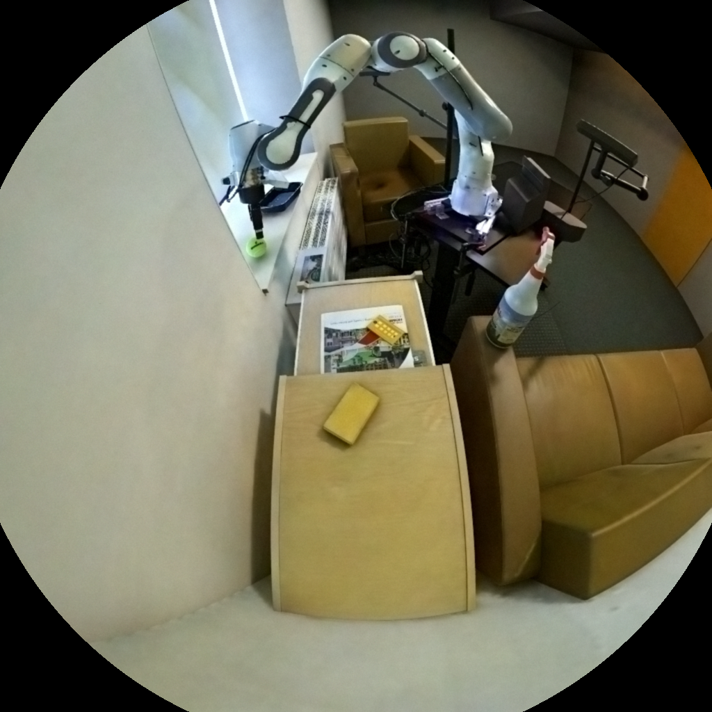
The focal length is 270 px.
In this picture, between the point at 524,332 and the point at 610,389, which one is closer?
the point at 610,389

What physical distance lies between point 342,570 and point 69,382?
0.522m

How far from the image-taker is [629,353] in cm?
81.2

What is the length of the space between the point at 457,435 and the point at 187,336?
545 mm

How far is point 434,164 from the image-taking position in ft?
4.278

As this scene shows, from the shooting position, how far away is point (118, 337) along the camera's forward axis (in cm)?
25.6

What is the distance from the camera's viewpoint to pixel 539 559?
1.224 feet

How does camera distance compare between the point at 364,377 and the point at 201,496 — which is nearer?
the point at 201,496

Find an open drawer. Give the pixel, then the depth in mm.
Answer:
(316, 294), 793 mm

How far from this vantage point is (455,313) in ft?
5.126

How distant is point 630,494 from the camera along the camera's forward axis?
0.322m

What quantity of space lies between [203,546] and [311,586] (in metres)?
0.218

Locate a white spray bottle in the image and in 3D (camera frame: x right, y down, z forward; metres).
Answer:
(505, 330), at (0.357, -0.060, 0.576)

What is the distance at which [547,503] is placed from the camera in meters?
0.494

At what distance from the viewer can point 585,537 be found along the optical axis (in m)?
0.272

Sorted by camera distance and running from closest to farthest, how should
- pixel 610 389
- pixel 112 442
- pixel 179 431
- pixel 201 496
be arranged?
pixel 112 442, pixel 179 431, pixel 201 496, pixel 610 389

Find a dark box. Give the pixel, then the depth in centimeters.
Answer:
[528,197], 67.3 centimeters

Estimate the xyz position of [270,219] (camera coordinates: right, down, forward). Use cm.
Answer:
(-33.0, -52.9, 92.3)

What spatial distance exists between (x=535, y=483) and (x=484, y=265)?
24.43 inches

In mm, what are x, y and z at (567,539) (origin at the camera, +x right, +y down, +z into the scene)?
(398, 347, 315)

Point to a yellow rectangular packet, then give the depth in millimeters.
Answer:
(383, 327), 698 millimeters
